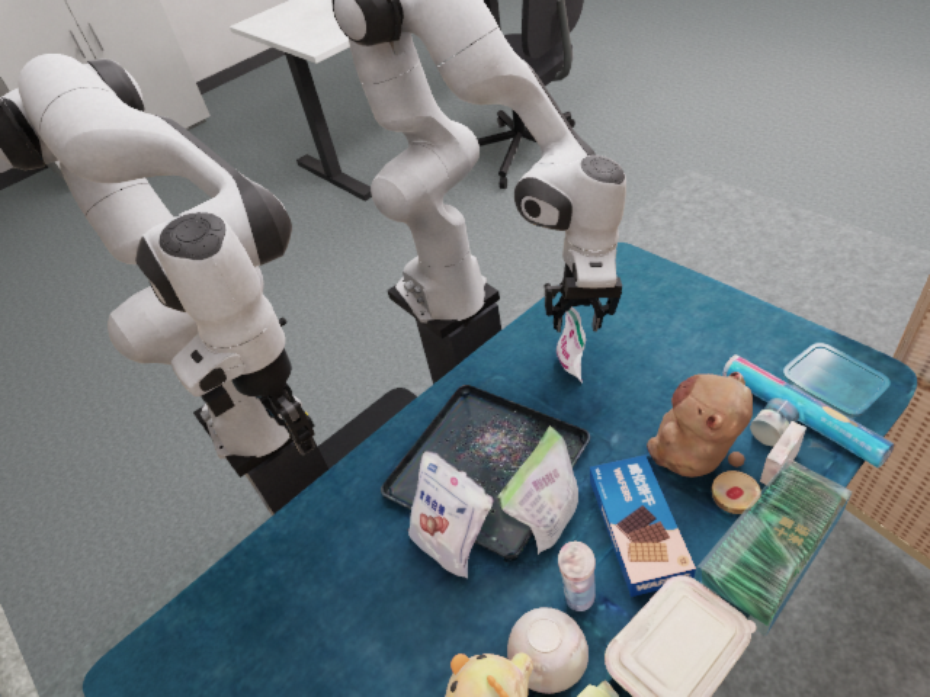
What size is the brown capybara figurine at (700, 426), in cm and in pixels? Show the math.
Real span ≈ 18.2 cm
Edges: (676, 473), (728, 376)
Span in pixels = √((728 − 676)² + (473 − 376)²) = 110 px
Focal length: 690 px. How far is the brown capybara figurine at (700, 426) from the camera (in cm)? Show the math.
Distance from the camera = focal length × real span / span in pixels = 690 × 18.2 / 110 = 114.2 cm
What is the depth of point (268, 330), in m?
0.797
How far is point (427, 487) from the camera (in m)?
1.085
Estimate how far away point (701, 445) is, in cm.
108.2
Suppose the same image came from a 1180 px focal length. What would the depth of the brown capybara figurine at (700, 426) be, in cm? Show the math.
Distance from the camera = focal length × real span / span in pixels = 1180 × 18.2 / 110 = 195.2 cm
